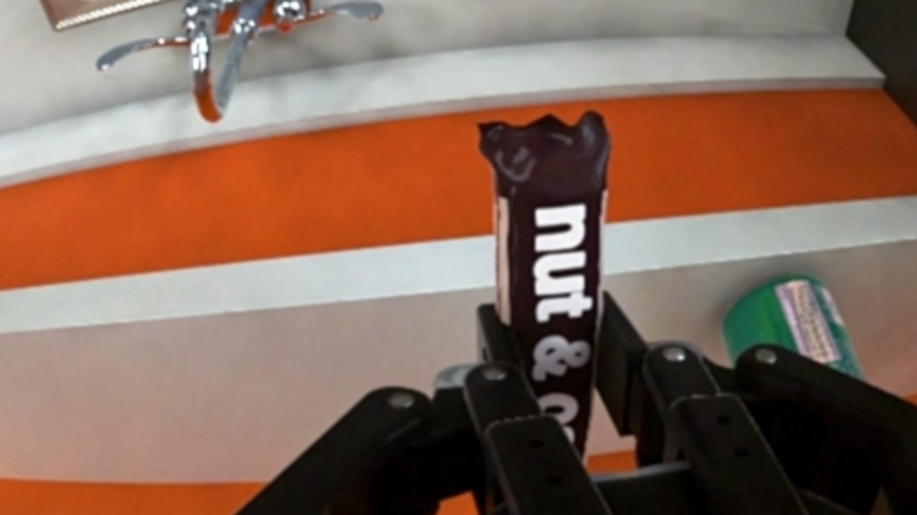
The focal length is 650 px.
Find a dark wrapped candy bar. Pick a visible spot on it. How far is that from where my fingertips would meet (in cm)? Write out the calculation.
Where the fingertips would meet: at (542, 330), depth ≈ 16.7 cm
Dark wrapped candy bar: at (531, 249), depth ≈ 13.8 cm
Forward = object depth − fingertip depth = 13.8 − 16.7 = -2.9 cm
Right of the fingertips ≈ -1.0 cm
Down from the fingertips ≈ -2.0 cm
Distance = √(forward² + right² + down²) = √((-2.9)² + (-1.0)² + (-2.0)²) = 3.7 cm
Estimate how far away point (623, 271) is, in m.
0.25
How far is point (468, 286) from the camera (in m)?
0.26
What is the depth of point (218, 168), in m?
0.67
